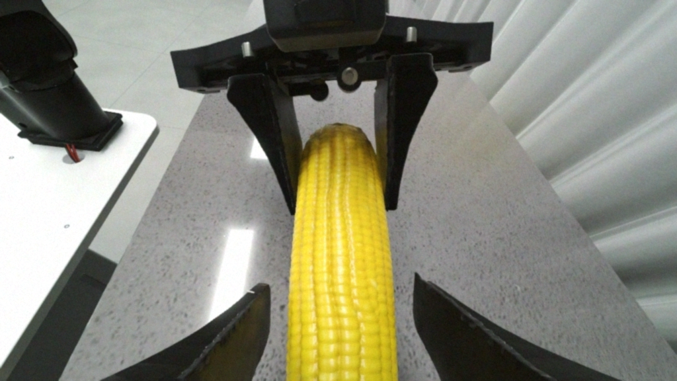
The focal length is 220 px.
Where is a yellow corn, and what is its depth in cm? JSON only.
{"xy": [322, 302], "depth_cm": 7.2}
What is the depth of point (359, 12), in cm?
7.2
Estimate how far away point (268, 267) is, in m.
0.205
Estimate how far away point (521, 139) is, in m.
0.451
